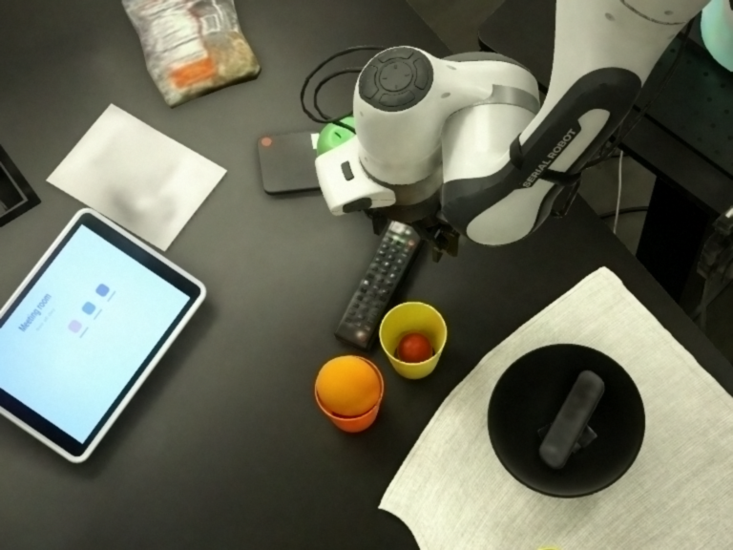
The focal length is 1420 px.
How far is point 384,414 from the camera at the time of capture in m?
1.677

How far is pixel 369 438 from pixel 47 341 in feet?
1.310

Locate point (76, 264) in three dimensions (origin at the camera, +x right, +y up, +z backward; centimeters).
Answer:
(-34.9, 1.2, -171.0)

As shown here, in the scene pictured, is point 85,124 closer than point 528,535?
No

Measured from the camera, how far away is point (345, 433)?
5.485 ft

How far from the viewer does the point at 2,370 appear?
166.7 cm

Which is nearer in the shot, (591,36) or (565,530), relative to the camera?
(591,36)

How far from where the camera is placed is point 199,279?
1766mm

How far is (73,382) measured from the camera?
1.673 meters

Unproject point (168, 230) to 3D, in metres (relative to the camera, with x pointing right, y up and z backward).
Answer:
(-0.251, 0.056, -1.794)

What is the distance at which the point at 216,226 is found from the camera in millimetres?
1794

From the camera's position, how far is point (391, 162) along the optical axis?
1363 mm

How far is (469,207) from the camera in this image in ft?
4.243

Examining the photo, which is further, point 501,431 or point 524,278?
point 524,278

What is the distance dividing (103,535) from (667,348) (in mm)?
697

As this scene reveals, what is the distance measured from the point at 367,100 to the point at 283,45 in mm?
619

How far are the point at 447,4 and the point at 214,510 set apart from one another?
4.667ft
